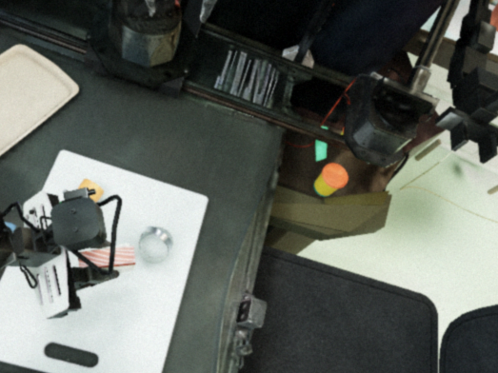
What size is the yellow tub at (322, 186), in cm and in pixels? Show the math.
True span ≈ 8.6 cm
Opposite edges: (314, 189), (344, 169)
Span in the image = √((344 - 314)² + (189 - 169)²) = 36 px
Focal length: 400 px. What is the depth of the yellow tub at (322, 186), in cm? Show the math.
Distance = focal length · true span / span in the image = 400 · 8.6 / 36 = 95.6 cm
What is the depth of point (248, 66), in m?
0.89
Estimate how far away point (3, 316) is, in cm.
59.7
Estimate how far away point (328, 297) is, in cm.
89.9
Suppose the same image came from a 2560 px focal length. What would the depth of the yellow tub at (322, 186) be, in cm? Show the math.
Distance = focal length · true span / span in the image = 2560 · 8.6 / 36 = 611.6 cm
